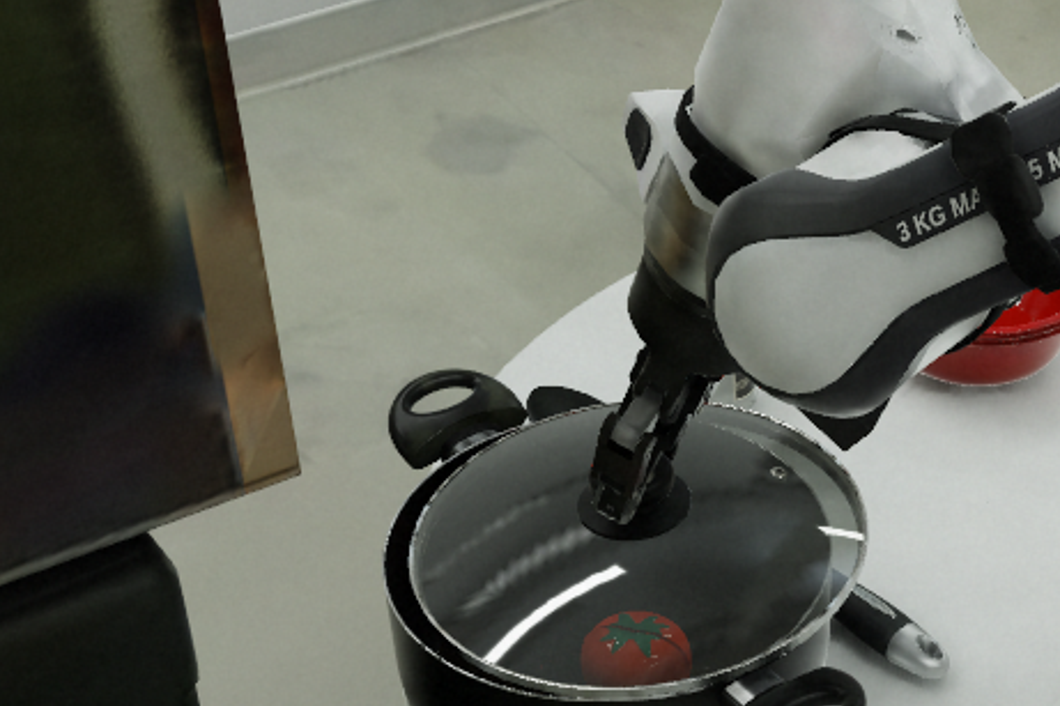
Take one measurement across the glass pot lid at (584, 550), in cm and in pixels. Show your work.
Actual size ≈ 24.5 cm
Edge pixels: (409, 550), (866, 550)
Apparent size = 866 - 409 = 457 px
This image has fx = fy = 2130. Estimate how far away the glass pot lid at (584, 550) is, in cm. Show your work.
Depth = focal length * actual size / apparent size = 2130 * 24.5 / 457 = 114.2 cm
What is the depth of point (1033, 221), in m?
0.745
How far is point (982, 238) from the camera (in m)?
0.761
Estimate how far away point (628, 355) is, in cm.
148.1
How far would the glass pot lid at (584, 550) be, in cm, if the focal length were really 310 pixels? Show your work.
Depth = focal length * actual size / apparent size = 310 * 24.5 / 457 = 16.6 cm
